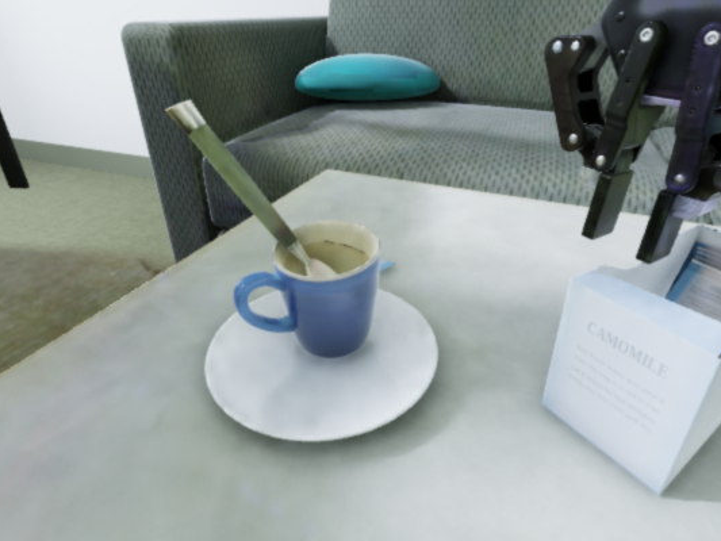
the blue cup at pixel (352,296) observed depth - 24.7 cm
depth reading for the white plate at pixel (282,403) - 24.6 cm
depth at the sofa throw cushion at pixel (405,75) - 93.6 cm
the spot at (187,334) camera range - 31.0 cm
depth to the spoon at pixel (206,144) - 24.4 cm
